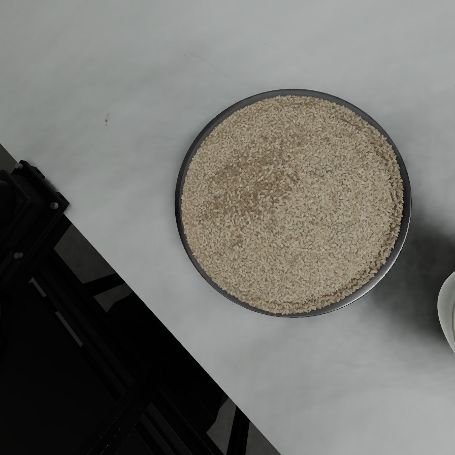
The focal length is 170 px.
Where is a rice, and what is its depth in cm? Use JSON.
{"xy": [306, 208], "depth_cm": 14.4}
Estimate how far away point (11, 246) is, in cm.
25.5
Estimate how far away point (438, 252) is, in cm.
17.5
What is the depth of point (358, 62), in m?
0.208
